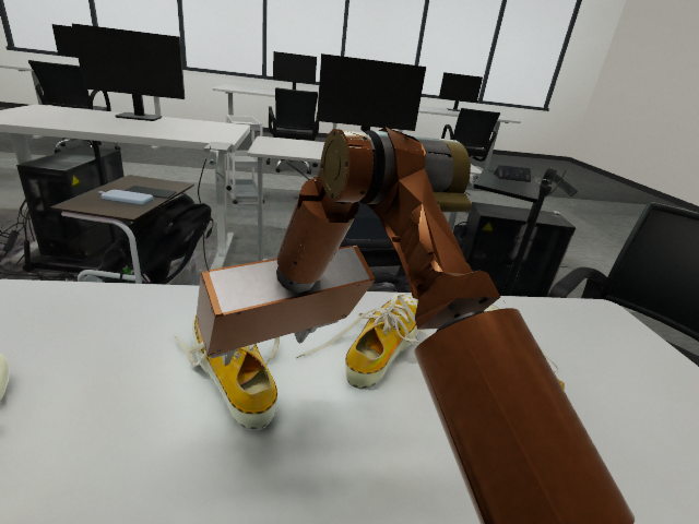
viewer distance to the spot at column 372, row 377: 22.7 in
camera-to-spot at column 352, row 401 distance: 22.3 in
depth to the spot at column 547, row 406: 6.4 in
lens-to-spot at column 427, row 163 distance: 10.1 in
